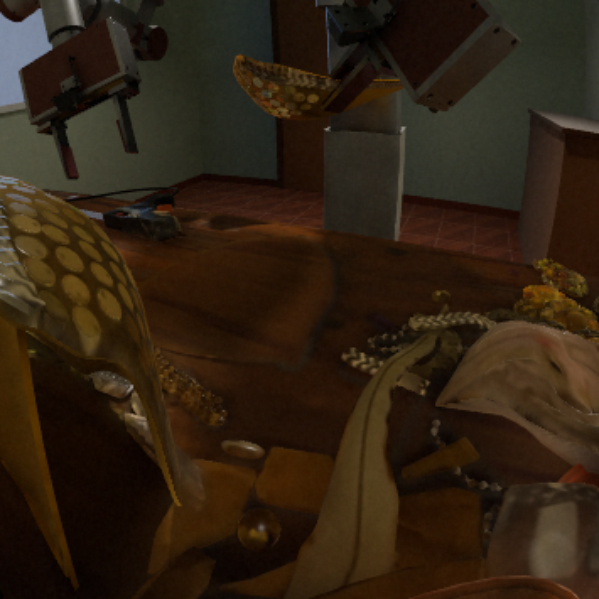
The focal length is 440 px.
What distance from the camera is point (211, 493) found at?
0.596 feet

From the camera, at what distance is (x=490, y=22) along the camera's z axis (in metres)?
0.217

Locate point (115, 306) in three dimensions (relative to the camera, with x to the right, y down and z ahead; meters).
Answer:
(-0.056, 0.003, 0.127)

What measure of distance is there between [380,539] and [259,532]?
47 millimetres

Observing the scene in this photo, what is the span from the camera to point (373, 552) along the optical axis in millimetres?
147

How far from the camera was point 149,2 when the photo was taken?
722 mm

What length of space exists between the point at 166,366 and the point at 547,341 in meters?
0.221

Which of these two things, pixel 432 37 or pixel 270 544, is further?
pixel 432 37

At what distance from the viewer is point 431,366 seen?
0.269 metres

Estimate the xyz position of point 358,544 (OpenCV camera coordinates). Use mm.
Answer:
(26, 93, 151)

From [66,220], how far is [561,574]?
0.698ft

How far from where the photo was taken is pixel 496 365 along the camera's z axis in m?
0.212

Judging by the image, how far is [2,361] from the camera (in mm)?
136

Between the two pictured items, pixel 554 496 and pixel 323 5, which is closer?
pixel 554 496

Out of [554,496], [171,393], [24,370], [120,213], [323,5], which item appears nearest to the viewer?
[24,370]

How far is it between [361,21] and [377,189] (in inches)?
20.13

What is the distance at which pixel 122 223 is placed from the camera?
452mm
